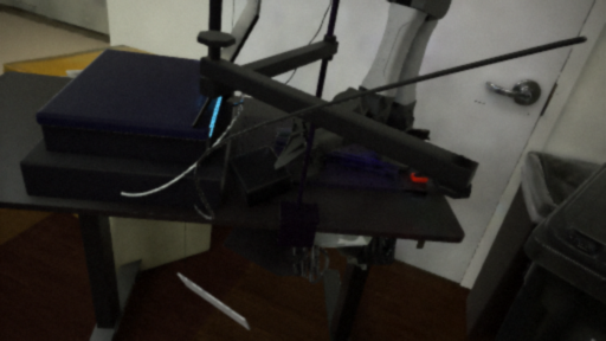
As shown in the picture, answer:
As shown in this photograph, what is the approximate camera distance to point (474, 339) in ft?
5.348

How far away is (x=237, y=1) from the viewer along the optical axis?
171.5 centimetres

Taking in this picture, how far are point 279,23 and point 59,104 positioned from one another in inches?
42.07

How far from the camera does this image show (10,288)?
5.102ft

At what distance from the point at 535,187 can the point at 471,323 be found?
0.629 meters

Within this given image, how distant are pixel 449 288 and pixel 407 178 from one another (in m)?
1.044

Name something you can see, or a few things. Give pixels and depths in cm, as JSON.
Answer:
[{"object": "dark grey box", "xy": [258, 175], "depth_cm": 87.7}]

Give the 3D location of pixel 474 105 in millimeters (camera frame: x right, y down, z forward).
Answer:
(612, -231, 1544)

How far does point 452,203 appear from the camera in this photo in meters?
1.744

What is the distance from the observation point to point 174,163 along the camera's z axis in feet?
2.760

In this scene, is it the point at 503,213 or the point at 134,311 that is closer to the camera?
the point at 134,311

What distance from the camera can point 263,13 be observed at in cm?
169.5

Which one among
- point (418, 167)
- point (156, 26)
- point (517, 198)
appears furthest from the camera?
point (156, 26)

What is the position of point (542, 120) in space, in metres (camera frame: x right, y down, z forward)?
(0.821, -0.172, 1.478)

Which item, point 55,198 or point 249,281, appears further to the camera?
point 249,281

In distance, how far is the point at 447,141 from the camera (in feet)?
5.375

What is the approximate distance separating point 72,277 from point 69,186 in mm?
1008

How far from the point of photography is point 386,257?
41.25 inches
